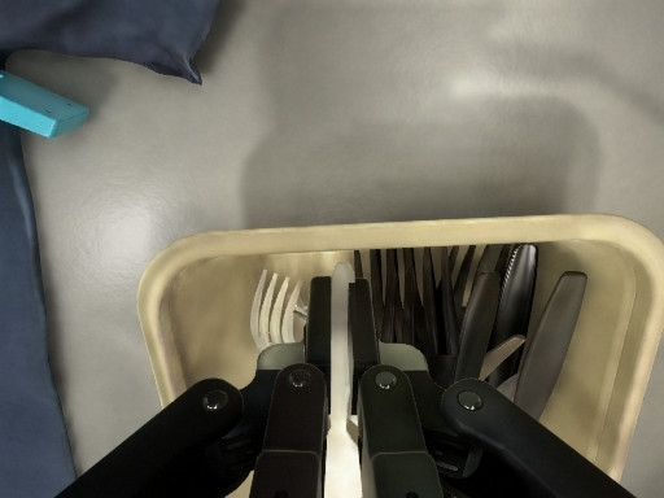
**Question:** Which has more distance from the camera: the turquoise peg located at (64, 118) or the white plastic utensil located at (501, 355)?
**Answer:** white plastic utensil

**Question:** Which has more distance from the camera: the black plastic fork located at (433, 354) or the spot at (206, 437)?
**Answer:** black plastic fork located at (433, 354)

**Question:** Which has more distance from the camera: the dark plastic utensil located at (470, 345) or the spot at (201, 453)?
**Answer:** dark plastic utensil located at (470, 345)

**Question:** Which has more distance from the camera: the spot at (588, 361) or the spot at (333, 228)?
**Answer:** spot at (588, 361)

